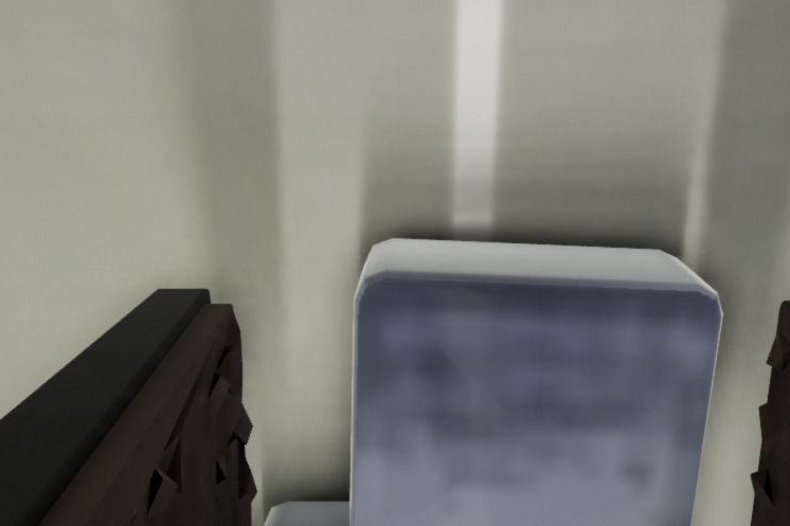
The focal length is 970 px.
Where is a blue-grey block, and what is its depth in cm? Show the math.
Location: (611, 419)
Edges: (351, 395), (708, 411)
Apparent size = √((708 - 351)² + (411 - 395)²) = 357 px
Physical size ≈ 3.1 cm
Distance from the camera = focal length × physical size / apparent size = 970 × 3.1 / 357 = 8.4 cm
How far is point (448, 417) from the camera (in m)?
0.086
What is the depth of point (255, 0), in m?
0.091
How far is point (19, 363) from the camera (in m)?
0.103
